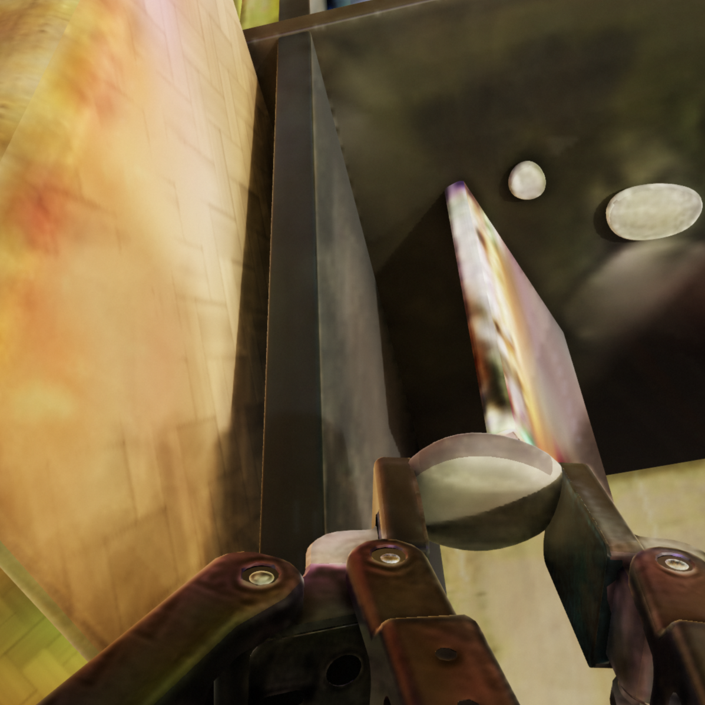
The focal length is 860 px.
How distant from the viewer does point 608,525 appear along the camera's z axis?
0.460 feet

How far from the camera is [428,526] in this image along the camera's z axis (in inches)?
6.65

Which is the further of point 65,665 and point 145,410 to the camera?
point 65,665

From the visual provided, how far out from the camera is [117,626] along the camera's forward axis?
6.10 inches

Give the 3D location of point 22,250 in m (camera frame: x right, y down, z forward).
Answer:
(-0.057, -0.018, 0.149)

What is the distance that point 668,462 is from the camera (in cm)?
64.3

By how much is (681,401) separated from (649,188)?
195 millimetres

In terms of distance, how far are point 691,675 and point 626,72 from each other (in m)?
0.388

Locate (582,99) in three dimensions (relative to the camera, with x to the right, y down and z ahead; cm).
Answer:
(11.7, -12.8, 43.5)

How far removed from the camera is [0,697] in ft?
1.470

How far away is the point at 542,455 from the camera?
6.23 inches

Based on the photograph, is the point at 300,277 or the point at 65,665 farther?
the point at 65,665

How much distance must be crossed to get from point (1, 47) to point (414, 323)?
0.367 metres

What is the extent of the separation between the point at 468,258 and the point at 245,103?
5.03 inches

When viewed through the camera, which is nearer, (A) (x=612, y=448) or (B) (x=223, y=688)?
(B) (x=223, y=688)

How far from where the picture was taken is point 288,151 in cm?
32.9

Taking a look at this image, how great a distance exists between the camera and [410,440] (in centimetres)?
54.4
